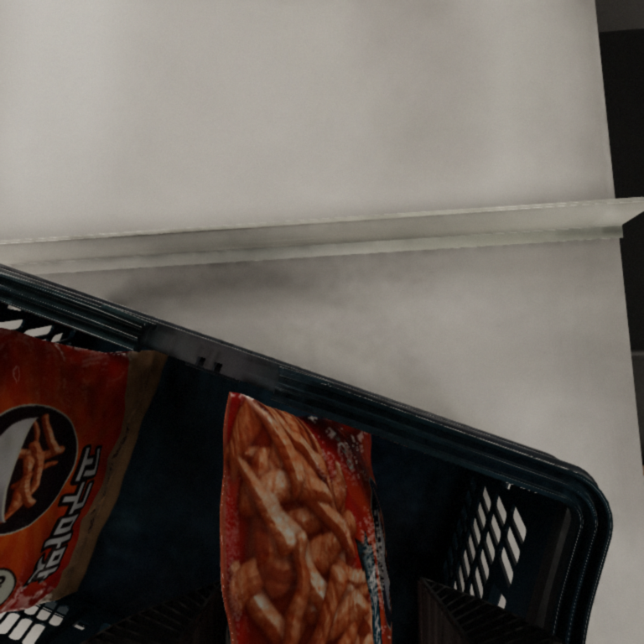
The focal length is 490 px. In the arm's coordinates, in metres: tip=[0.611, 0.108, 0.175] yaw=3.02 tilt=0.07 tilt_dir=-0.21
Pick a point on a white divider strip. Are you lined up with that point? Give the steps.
White divider strip: at (553, 227)
Spot straight below the gripper: (337, 517)
Gap right in the picture ≈ 0.149 m
Gap up in the picture ≈ 0.190 m
Picture right, in the arm's axes = (cos(yaw), sin(yaw)) = (cos(3.02), sin(3.02)) = (-0.993, 0.121)
Picture up, in the arm's axes = (-sin(yaw), cos(yaw)) = (-0.121, -0.993)
Move = gap right · picture right + gap up · picture up = 0.149 · (-0.993, 0.121) + 0.190 · (-0.121, -0.993) = (-0.171, -0.171) m
Target = tip + move = (0.611, 0.108) + (-0.171, -0.171) = (0.440, -0.063) m
Distance to move = √((-0.171)² + (-0.171)²) = 0.242 m
Lined up (within 0.02 m)? 0.242 ≥ 0.02, so no
